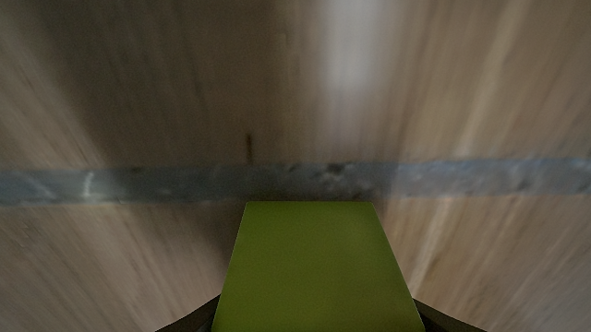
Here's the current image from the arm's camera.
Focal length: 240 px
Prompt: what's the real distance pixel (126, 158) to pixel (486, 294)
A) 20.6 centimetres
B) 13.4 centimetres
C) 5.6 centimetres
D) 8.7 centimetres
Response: A

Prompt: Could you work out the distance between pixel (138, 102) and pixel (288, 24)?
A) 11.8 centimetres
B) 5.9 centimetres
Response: B

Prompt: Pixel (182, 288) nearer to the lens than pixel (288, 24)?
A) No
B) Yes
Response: A

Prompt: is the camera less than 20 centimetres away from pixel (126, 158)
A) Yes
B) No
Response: A

